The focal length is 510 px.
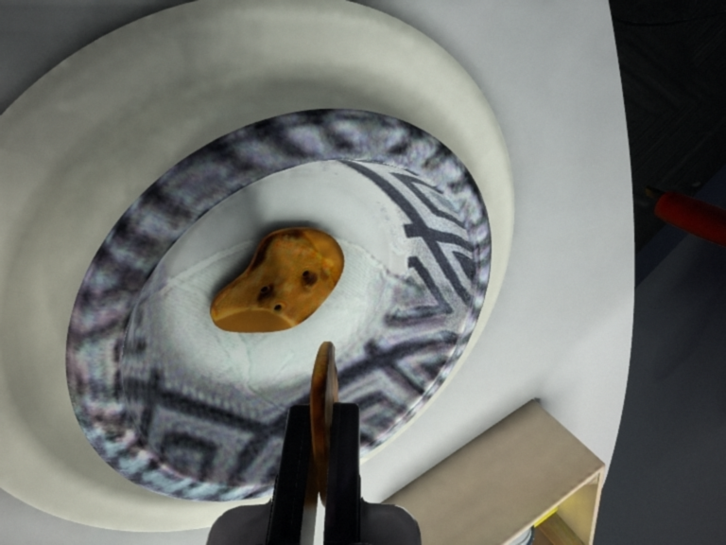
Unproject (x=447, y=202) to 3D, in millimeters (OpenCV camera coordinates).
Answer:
(29, -24, 174)

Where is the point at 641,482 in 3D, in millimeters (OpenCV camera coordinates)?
(793, 596, 1447)

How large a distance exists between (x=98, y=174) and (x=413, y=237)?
116mm

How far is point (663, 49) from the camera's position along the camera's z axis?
4.481 ft

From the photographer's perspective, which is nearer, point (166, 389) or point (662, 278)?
point (166, 389)

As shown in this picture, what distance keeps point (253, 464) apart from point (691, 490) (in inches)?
62.54

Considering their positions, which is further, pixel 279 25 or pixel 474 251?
pixel 474 251

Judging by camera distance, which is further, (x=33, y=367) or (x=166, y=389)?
(x=166, y=389)

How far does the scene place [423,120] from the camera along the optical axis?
187 millimetres

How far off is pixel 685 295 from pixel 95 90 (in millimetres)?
1898

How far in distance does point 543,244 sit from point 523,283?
2.4 centimetres

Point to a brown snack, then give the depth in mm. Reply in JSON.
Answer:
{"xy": [303, 251], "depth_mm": 186}

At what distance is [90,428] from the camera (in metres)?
0.15

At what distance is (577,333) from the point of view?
0.34 m

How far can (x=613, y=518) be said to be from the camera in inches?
56.54

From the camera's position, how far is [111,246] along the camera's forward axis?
0.13 meters

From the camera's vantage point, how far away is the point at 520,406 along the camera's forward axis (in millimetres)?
348

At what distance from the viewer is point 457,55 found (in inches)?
7.51
